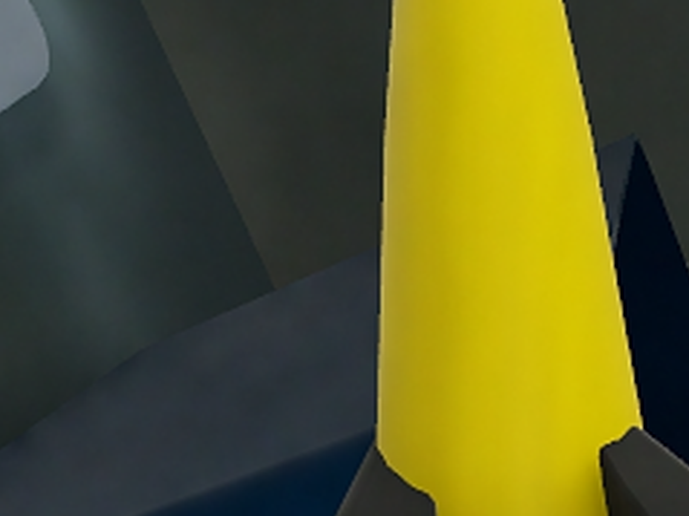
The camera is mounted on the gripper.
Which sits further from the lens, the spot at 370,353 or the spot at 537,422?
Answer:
The spot at 370,353.
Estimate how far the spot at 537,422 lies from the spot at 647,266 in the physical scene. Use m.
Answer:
About 0.528 metres.
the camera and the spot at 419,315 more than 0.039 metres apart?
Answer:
Yes.
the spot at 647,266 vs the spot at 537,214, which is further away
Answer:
The spot at 647,266.
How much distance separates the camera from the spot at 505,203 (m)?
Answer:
About 0.094 metres.
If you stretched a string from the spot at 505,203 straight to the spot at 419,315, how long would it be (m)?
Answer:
About 0.011 metres.
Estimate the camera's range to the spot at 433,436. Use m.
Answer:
About 0.081 metres.
